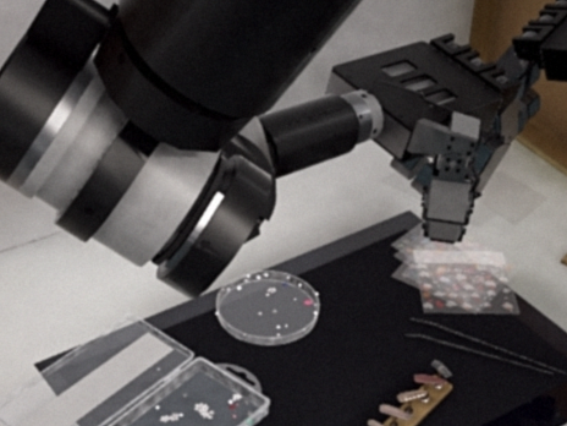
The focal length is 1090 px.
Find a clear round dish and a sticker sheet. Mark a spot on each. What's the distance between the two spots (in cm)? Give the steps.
Clear round dish: at (258, 328), depth ~ 105.1 cm
Sticker sheet: at (488, 294), depth ~ 111.0 cm
Gap in the image plane ~ 23.3 cm
Depth gap = 111.0 - 105.1 = 5.9 cm
Straight-line distance = sqrt(gap in the image plane**2 + depth gap**2) = sqrt(23.3**2 + 5.9**2) = 24.0 cm
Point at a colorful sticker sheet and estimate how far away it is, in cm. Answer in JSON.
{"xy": [407, 241], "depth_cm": 117.5}
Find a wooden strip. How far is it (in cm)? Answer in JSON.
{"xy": [434, 387], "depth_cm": 100.0}
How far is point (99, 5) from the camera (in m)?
0.473
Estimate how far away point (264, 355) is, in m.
1.025
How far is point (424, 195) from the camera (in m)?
0.918
